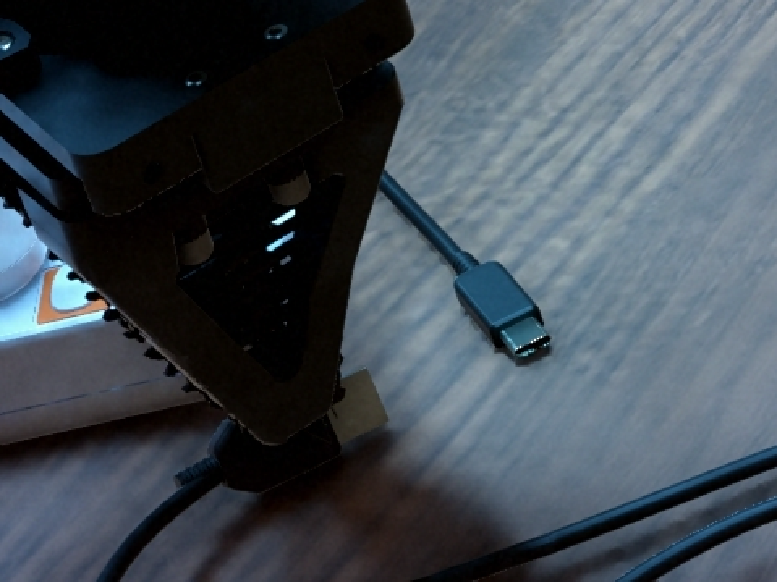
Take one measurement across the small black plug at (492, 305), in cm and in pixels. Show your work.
Real size ≈ 1.2 cm
Endpoints: (474, 321), (518, 284)
Size in the image = √((518 − 474)² + (321 − 284)²) = 57 px
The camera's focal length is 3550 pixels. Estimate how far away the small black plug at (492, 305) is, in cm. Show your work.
Depth = focal length × real size / size in the image = 3550 × 1.2 / 57 = 74.7 cm
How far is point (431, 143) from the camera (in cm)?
78.1
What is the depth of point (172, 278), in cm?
61.8
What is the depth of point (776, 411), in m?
0.675
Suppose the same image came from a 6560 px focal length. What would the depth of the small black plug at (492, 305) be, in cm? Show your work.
Depth = focal length × real size / size in the image = 6560 × 1.2 / 57 = 138.1 cm
